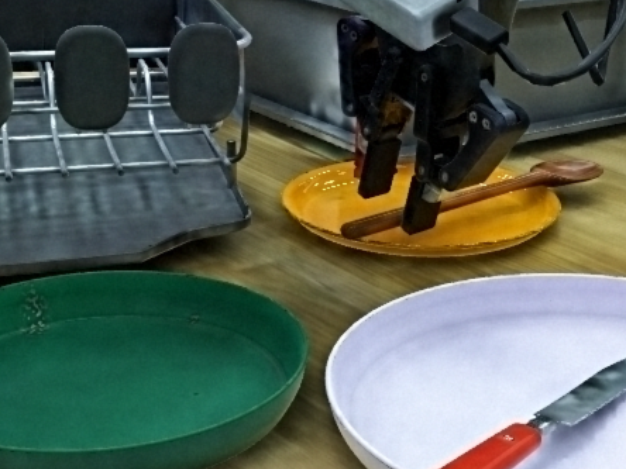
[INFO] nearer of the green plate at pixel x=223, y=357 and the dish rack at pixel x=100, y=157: The green plate.
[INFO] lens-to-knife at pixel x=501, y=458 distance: 47.3cm.
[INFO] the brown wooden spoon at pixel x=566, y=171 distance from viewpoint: 85.6cm.
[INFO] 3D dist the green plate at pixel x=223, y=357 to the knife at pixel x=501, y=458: 18.2cm.
